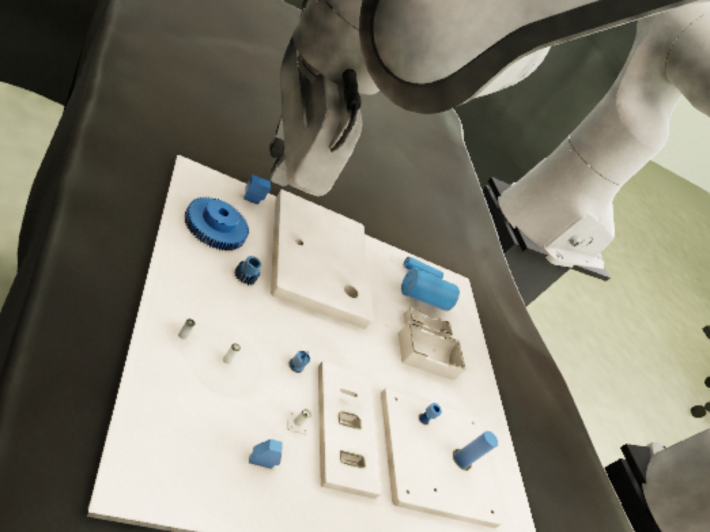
Question: To grasp the large blue gear near (221, 221), what opening width is needed? Answer in a sentence.
Answer: The true width of the large blue gear near (221, 221) is 61 millimeters.

Question: The large blue cylinder near (423, 282) or the blue cylinder near (460, 456): which one is nearer the camera? Answer in a sentence.
Answer: The large blue cylinder near (423, 282) and the blue cylinder near (460, 456) differ in depth, and the closer of them is the blue cylinder.

